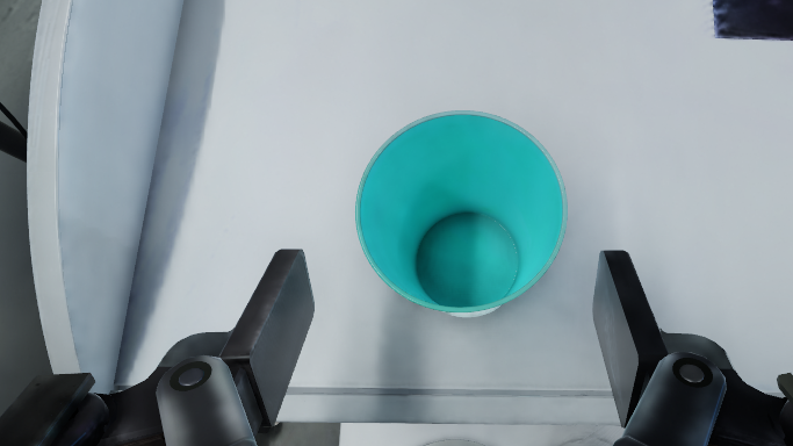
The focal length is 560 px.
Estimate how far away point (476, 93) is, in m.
0.211
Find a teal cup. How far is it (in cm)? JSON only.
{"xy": [453, 232], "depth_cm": 19.3}
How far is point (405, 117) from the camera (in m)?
0.208
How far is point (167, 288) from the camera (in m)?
0.191
